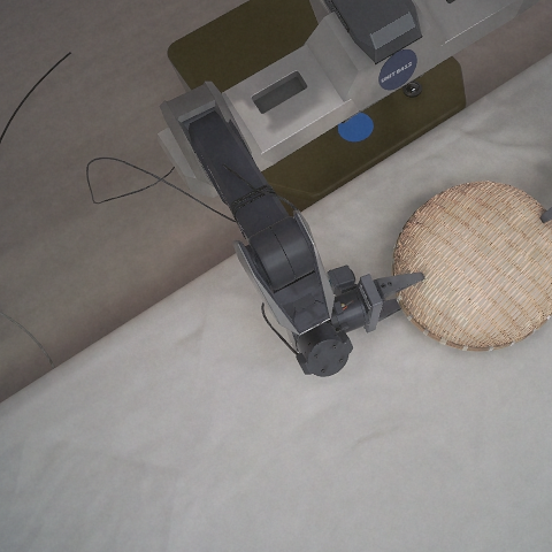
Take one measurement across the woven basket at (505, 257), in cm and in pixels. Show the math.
Physical span ≈ 25.6 cm
Edge pixels: (423, 204), (536, 330)
Span in the image = sqrt((536 - 423)^2 + (330 - 204)^2) = 169 px
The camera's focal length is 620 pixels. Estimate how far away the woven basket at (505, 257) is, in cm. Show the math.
Distance from the camera = focal length * physical span / span in the image = 620 * 25.6 / 169 = 93.9 cm
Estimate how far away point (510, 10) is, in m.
1.092
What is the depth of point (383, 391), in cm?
95.1
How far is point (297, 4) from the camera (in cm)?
148.1
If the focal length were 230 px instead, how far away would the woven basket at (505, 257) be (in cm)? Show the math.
Distance from the camera = focal length * physical span / span in the image = 230 * 25.6 / 169 = 34.8 cm
